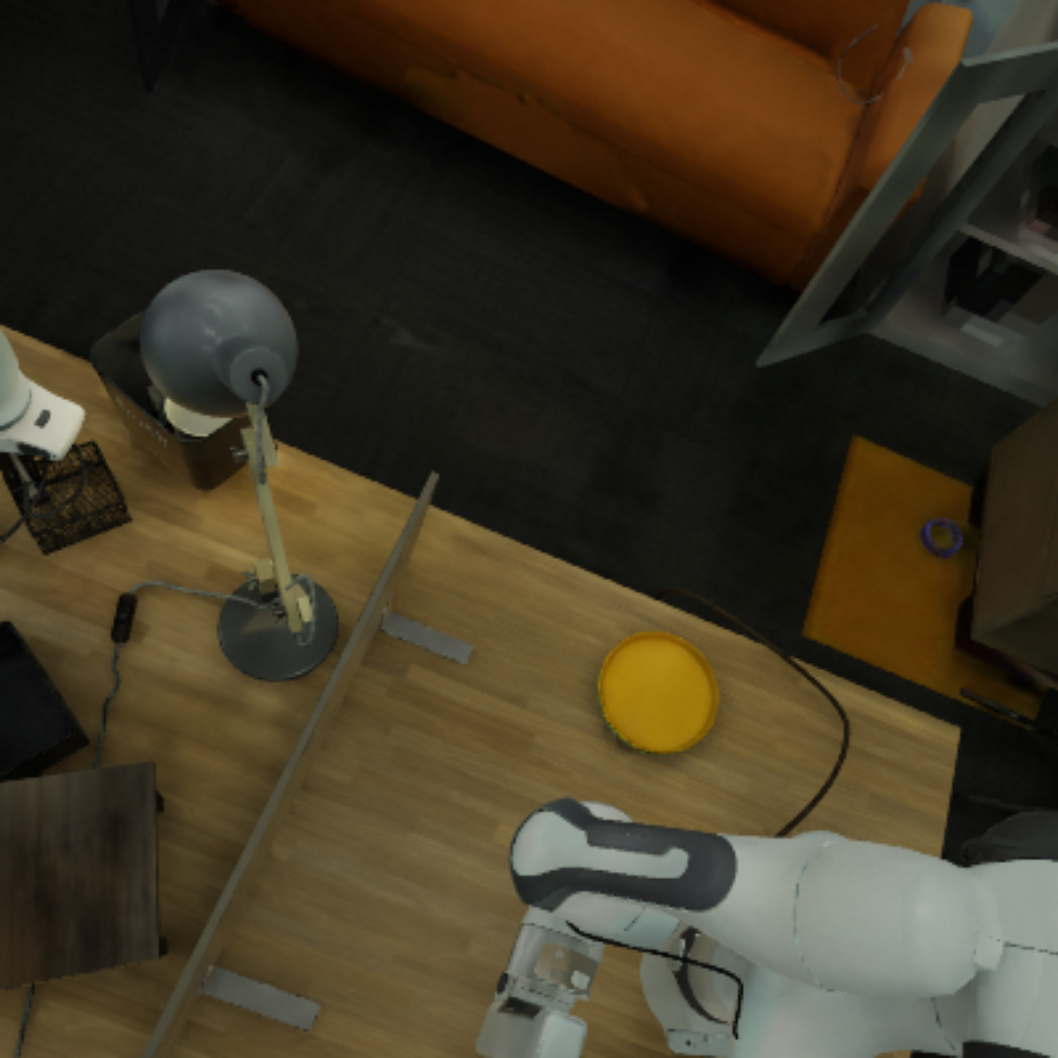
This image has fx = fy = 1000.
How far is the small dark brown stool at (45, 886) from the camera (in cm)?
100.0
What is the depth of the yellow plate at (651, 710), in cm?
143.0
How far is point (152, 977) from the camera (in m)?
1.122
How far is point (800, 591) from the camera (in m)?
2.409
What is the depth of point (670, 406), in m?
2.532
